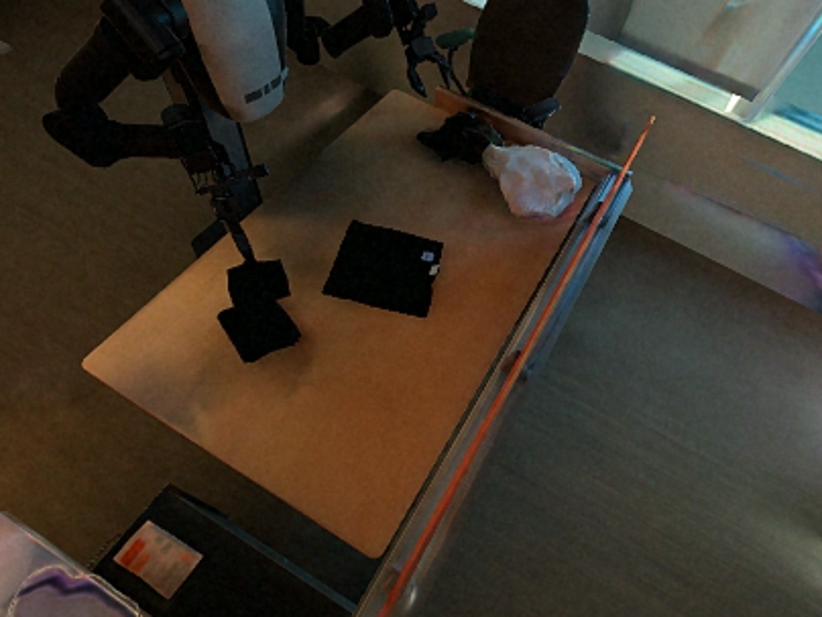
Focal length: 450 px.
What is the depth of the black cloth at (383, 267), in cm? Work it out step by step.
Real size ≈ 31.0 cm
Edge pixels: (337, 256), (434, 280)
Apparent size = √((434 − 337)² + (280 − 256)²) = 100 px
Depth = focal length × real size ÷ apparent size = 450 × 31.0 ÷ 100 = 139.5 cm
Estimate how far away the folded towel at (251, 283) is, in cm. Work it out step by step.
Real size ≈ 13.9 cm
Edge pixels: (228, 288), (286, 276)
Apparent size = √((286 − 228)² + (288 − 276)²) = 59 px
Depth = focal length × real size ÷ apparent size = 450 × 13.9 ÷ 59 = 106.0 cm
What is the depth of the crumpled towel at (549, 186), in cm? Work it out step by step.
Real size ≈ 20.7 cm
Edge pixels: (531, 219), (561, 166)
Apparent size = √((561 − 531)² + (219 − 166)²) = 61 px
Depth = focal length × real size ÷ apparent size = 450 × 20.7 ÷ 61 = 152.7 cm
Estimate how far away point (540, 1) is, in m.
1.715
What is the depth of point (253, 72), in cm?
111.0
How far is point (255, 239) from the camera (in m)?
1.388
